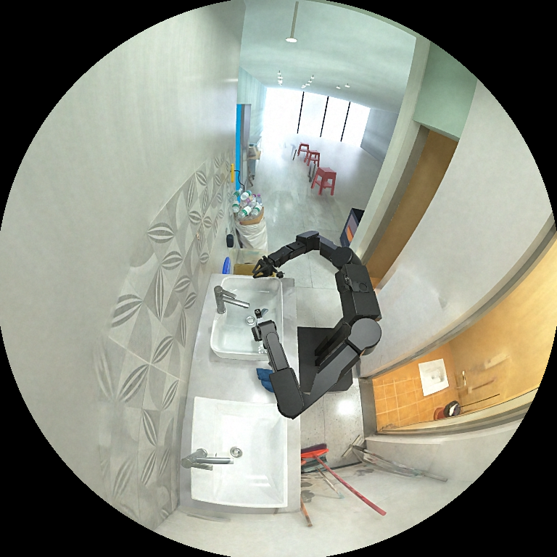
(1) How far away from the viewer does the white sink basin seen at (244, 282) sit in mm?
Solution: approximately 1204 mm
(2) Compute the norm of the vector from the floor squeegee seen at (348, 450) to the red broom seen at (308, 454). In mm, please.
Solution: approximately 412 mm
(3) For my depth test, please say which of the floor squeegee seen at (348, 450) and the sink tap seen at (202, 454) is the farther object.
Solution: the floor squeegee
